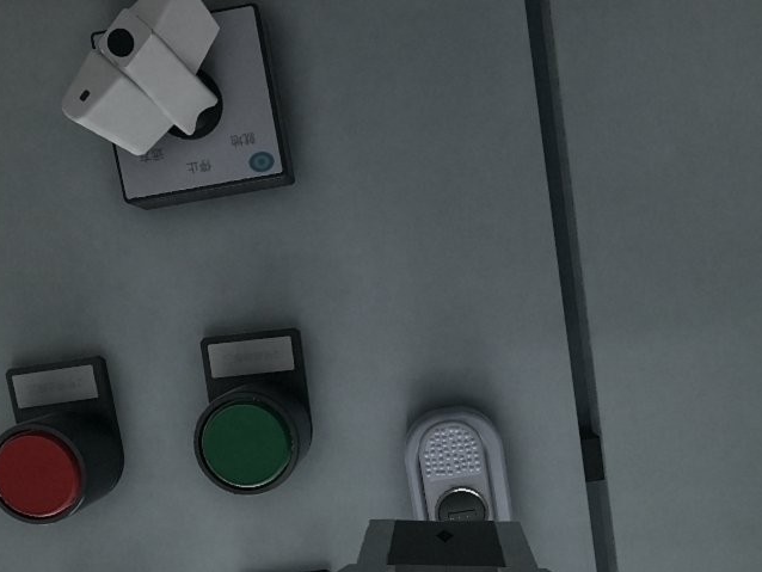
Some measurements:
Lining the jaws up with the spot at pixel (x=139, y=567) requires a translation of 10.0 cm to the left and 3.8 cm down.
From the fingertips, the distance to the spot at pixel (x=309, y=477) comes to 6.5 cm.
The horizontal offset in the image from the tool tip to the spot at pixel (x=325, y=75) is 3.6 cm to the left.
Looking down the gripper's axis, the fingertips are behind the spot at pixel (x=325, y=75) by 5.3 cm.
